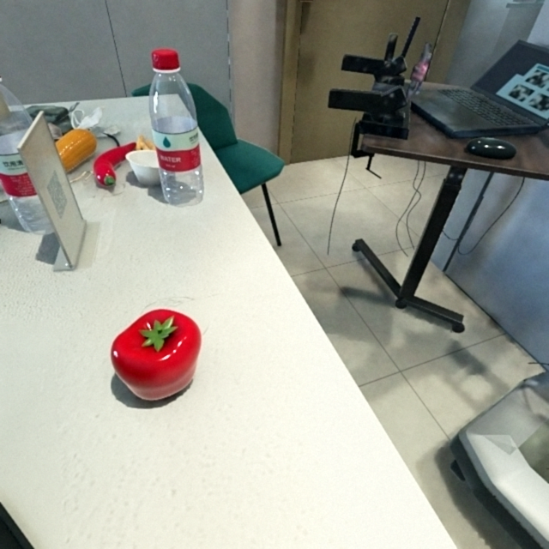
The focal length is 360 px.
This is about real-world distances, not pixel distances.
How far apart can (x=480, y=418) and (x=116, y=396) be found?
99.8 cm

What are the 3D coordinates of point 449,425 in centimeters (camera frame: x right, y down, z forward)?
(57.5, 49.9, 120.3)

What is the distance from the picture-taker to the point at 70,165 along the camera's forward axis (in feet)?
2.030

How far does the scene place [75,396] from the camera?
1.097ft

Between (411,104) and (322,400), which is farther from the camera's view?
(411,104)

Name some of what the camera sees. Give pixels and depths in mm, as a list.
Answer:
- clear water bottle (184,159): 512 mm
- computer mouse (485,146): 854 mm
- red chili pepper (100,166): 589 mm
- table sign (58,197): 433 mm

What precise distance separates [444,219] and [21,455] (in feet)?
4.176

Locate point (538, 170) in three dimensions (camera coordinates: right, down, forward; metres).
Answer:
(0.601, -0.238, 0.832)

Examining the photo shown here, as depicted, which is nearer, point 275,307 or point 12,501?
point 12,501

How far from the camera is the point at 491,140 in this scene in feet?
2.823

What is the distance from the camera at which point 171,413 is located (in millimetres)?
326

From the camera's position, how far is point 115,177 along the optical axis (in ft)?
1.952

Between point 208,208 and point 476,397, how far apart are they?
1206 millimetres

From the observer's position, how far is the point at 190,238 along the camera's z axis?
0.512m

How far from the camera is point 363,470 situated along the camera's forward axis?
29.9 cm

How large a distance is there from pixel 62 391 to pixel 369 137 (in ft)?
2.833

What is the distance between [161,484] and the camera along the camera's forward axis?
285mm

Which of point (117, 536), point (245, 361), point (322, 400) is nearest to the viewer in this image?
point (117, 536)
